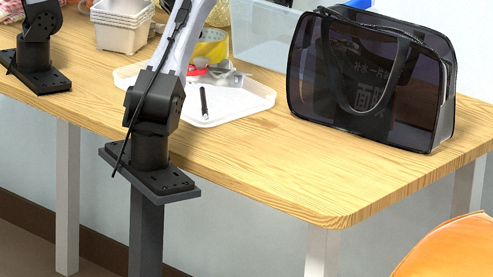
Query: Give your best guess for how wide the dark transparent bag @ 341,76 is.
Result: 0.21 m
Query: From where this photo was taken, how far away is the dark transparent bag @ 341,76?
Result: 2.80 m
Query: In three-dimensional space, how far apart are the small white container @ 121,31 and the dark transparent bag @ 341,76?
Result: 0.51 m
Query: Estimate the actual length of the dark transparent bag @ 341,76.
Result: 0.31 m
